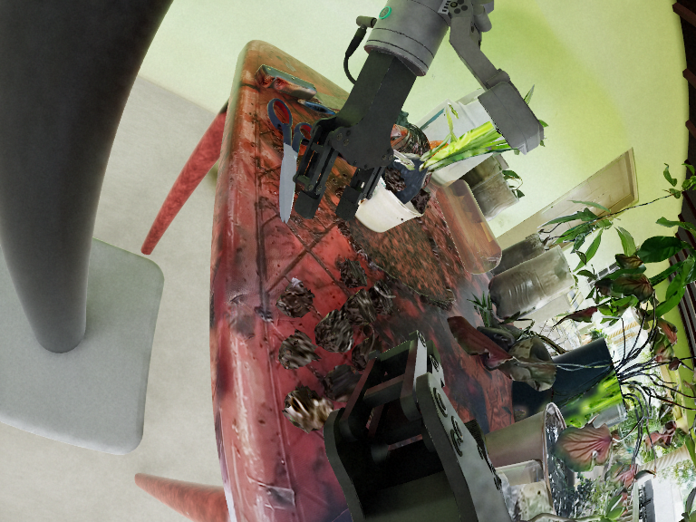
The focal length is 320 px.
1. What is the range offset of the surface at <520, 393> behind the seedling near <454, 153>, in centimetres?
13.4 cm
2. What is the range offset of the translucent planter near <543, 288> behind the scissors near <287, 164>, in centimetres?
20.4 cm
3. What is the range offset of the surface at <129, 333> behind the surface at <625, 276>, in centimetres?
17.4 cm
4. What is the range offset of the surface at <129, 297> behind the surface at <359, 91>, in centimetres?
39.1 cm
